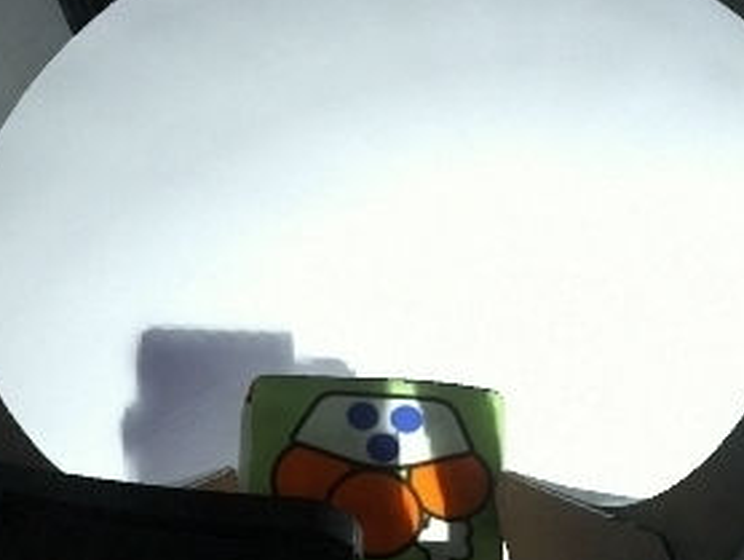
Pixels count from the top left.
What is the remaining forward travel for the fingers to reach the point at x=124, y=167? I need it in mm. Digits only.
=> 356
What forward distance along the gripper's pointing direction separates the fingertips from the point at x=515, y=146? I need it in mm. Digits only.
=> 385
Should the end effector go left or right so it's aligned with the point at x=183, y=132?
=> left
How far ahead, along the approach direction, is the point at x=183, y=132 from the gripper fingers? I need it in mm. Digits only.
=> 387
Lateral offset direction of the point at x=124, y=167 relative to the TCP: left or right?
=> left
teleop check: sideways distance from claw to the point at x=515, y=146? I need it in mm. Digits only. Positive means left.
=> -127
